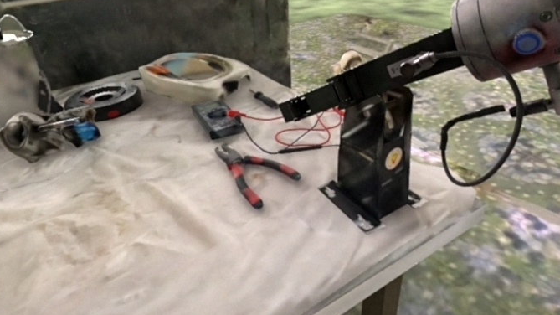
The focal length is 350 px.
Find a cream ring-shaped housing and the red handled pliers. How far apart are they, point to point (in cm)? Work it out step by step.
Cream ring-shaped housing: pixel (166, 83), depth ≈ 76.5 cm
Red handled pliers: pixel (230, 154), depth ≈ 58.4 cm
Offset across the image ≈ 22.7 cm
Depth offset = 76.5 − 58.4 = 18.1 cm
Straight-line distance = √(offset across the image² + depth offset²) = √(22.7² + 18.1²) = 29.0 cm
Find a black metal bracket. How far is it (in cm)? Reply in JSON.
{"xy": [388, 136], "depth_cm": 47.4}
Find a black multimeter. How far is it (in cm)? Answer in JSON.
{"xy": [208, 112], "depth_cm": 68.1}
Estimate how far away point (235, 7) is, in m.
1.197
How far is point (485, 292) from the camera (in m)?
1.104
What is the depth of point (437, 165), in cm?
170.7
